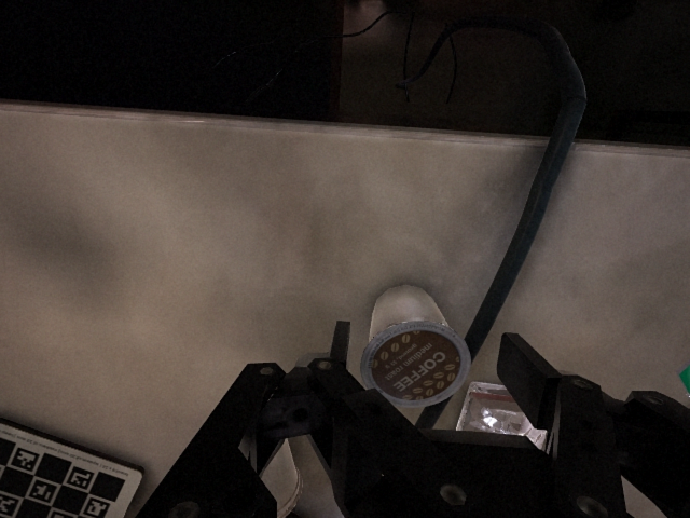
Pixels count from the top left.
Operator: Find the distance between the small tapered container at (405, 369) and the camera. Roughly is fine.
Robot: Around 6 inches.
Operator: If I'm looking through this camera, how far away is the point at (522, 500)? Roughly is fine.
Robot: Somewhere near 3 inches.
Operator: How far from the camera would you say the point at (138, 256) is? Roughly is fine.
Robot: Approximately 7 inches.
Operator: Let me know whether the point at (61, 250) is farther from the camera than 5 inches. Yes or no?
Robot: yes
Operator: Which is the far one, the point at (252, 96) or the point at (326, 272)?
Robot: the point at (252, 96)
Operator: I want to know how far the small tapered container at (405, 369) is from the point at (61, 250). Roughly is fine.
Robot: 8 inches or so.
